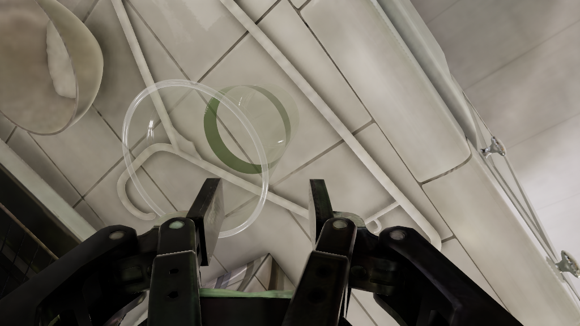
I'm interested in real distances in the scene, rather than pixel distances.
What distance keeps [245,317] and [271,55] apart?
0.21 m

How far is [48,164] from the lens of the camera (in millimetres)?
420

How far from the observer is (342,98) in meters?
0.27

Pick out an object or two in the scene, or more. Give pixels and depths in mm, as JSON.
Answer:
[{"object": "clear cup", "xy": [201, 142], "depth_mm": 265}]

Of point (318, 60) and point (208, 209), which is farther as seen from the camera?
point (318, 60)

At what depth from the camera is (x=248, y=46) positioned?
10.97 inches

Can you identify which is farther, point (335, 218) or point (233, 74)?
point (233, 74)

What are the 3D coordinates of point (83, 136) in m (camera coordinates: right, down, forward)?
(-0.221, -0.029, 0.382)

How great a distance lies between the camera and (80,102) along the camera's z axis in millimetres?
283

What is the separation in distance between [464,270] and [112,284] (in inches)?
10.35

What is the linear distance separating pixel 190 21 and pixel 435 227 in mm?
257

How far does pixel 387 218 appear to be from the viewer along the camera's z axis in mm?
292

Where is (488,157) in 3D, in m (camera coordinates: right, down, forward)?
(0.317, -0.009, 0.568)

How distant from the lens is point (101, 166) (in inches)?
15.33

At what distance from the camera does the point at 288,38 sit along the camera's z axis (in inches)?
10.46

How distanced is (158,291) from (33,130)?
304 millimetres

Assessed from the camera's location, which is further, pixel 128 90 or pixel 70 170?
pixel 70 170

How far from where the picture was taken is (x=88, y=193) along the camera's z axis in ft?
1.36
